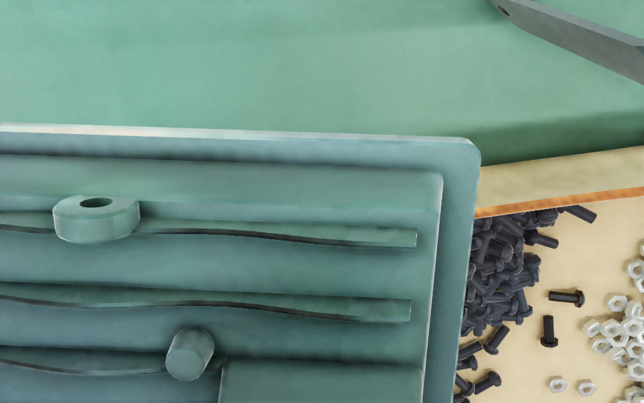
Relative to the camera, pixel (541, 321) sits at a depth of 212 mm.
From the viewpoint of this photo, the black screw at (556, 296) is 203 mm away.
Measured from the camera, pixel (60, 236) is 73 mm away.
The distance separating pixel (60, 236) and the black screw at (556, 296) is roughly 181 mm.
distance from pixel (367, 181) to pixel (154, 80) is roughly 125 mm
The distance from the camera to pixel (313, 225) is 78 mm.
Between pixel (139, 74) and pixel (537, 19), the lens is nearest to pixel (537, 19).
The real-world distance between pixel (537, 19) and pixel (139, 74) is approximately 124 mm.
